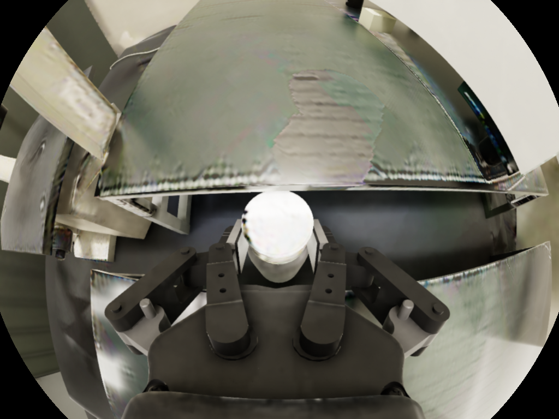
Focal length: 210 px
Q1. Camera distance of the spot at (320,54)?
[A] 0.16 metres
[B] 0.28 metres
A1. [A] 0.16 metres

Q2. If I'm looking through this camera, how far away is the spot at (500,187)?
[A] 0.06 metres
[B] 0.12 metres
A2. [B] 0.12 metres

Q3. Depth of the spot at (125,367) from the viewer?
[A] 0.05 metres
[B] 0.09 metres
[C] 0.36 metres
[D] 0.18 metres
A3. [B] 0.09 metres

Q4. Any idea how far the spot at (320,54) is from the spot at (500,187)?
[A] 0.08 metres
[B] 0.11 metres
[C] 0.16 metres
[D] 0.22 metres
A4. [D] 0.22 metres

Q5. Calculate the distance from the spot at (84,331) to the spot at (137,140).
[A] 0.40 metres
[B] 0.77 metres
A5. [A] 0.40 metres

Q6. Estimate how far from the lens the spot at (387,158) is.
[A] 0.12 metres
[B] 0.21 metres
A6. [A] 0.12 metres

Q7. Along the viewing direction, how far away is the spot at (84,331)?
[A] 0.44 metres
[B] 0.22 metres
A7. [B] 0.22 metres

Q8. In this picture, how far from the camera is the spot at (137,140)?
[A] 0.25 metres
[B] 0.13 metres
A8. [B] 0.13 metres

